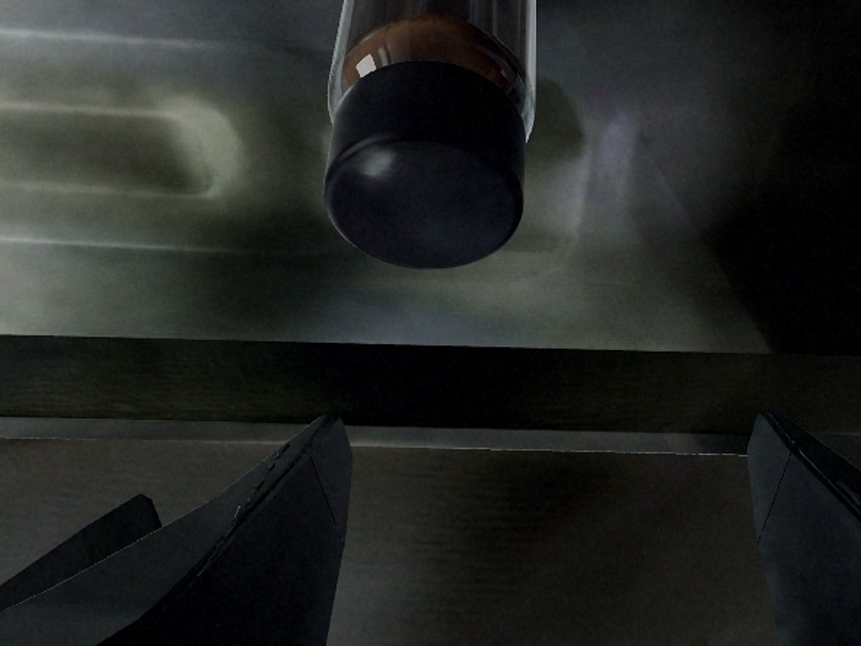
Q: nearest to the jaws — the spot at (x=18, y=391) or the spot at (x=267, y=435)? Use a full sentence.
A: Between the spot at (x=18, y=391) and the spot at (x=267, y=435), the closer to the fingers is the spot at (x=267, y=435).
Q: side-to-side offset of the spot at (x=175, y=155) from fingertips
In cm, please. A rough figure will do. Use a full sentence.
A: The lateral shift required before the jaws line up with the spot at (x=175, y=155) is 11 cm left.
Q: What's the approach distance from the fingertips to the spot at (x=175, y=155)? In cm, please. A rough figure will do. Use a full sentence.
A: Ignoring sideways offset, the spot at (x=175, y=155) is ahead of the fingertips along the gripper's pointing direction by 14 cm.
